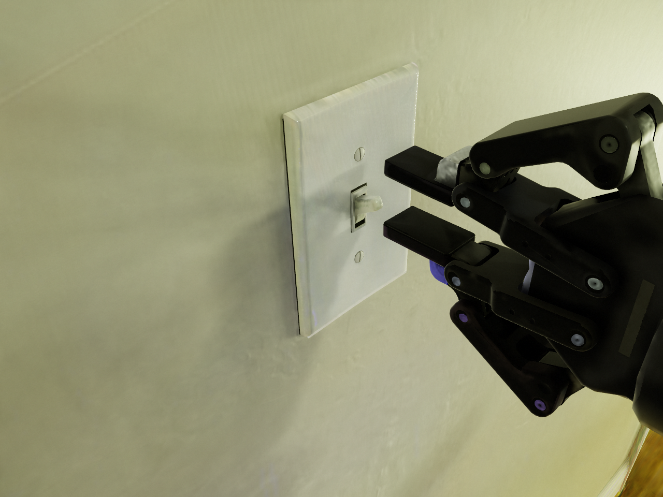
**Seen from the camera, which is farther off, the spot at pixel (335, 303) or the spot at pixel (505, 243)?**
the spot at pixel (335, 303)

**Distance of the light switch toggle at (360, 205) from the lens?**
29.7 cm

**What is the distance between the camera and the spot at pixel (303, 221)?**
27.6 cm

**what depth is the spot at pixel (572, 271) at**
21.0 cm

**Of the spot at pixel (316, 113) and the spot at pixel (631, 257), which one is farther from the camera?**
the spot at pixel (316, 113)

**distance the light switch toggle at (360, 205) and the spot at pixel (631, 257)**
13.0 cm

